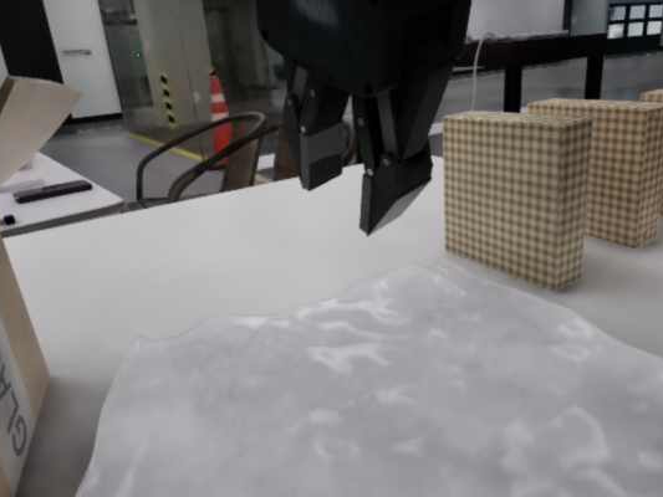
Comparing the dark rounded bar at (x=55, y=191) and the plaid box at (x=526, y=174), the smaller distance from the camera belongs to the plaid box.
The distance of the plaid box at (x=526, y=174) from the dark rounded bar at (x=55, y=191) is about 1137 millimetres.
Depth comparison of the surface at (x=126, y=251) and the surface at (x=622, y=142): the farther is the surface at (x=126, y=251).
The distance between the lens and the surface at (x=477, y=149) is 350 millimetres.
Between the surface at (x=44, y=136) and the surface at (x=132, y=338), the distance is 137 millimetres.
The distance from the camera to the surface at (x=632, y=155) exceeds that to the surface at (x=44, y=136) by 126 millimetres.
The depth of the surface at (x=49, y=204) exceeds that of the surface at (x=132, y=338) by 813 millimetres.
